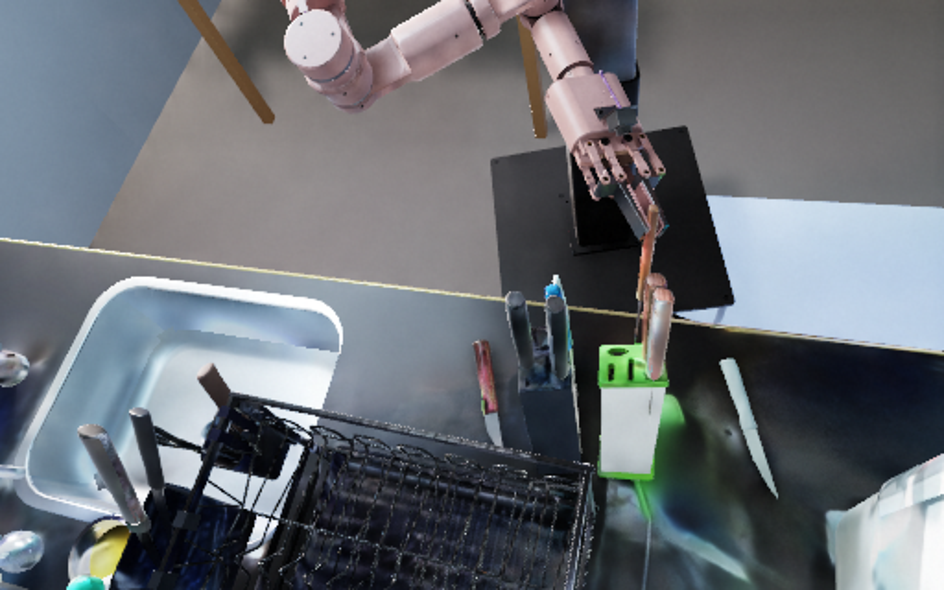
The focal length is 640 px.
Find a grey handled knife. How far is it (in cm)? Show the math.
Pixel: (755, 443)
Edges: (726, 359), (771, 490)
Apparent size = sqrt((771 - 726)**2 + (490 - 359)**2) = 139 px
Actual size ~ 17.7 cm
Distance from the camera = focal length * actual size / apparent size = 640 * 17.7 / 139 = 81.5 cm
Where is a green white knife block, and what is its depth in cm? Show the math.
Pixel: (622, 417)
Edges: (601, 412), (659, 413)
Apparent size = sqrt((659 - 601)**2 + (413 - 412)**2) = 58 px
Actual size ~ 6.6 cm
Distance from the camera = focal length * actual size / apparent size = 640 * 6.6 / 58 = 72.8 cm
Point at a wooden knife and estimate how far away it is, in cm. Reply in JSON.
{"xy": [649, 247], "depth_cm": 66.6}
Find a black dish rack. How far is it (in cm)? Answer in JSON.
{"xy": [590, 511], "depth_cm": 75.6}
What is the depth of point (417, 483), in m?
0.867
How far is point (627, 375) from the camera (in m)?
0.715
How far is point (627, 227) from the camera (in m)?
1.608
